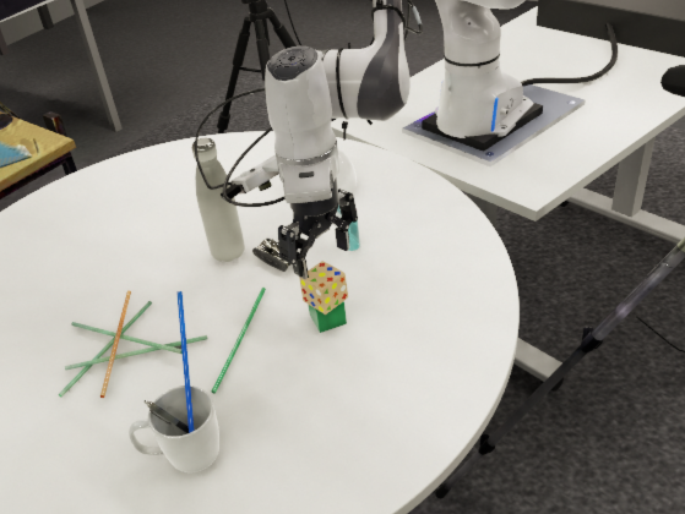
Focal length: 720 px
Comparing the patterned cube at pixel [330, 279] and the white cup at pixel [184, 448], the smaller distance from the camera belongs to the white cup.
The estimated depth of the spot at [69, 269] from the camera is 5 ft.
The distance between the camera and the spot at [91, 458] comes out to 3 ft.
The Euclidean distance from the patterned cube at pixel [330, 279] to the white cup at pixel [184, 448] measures 1 ft.
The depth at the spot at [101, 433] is 4 ft.
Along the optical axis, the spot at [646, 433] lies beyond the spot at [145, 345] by 2 ft.
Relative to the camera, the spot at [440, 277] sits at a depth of 4 ft.
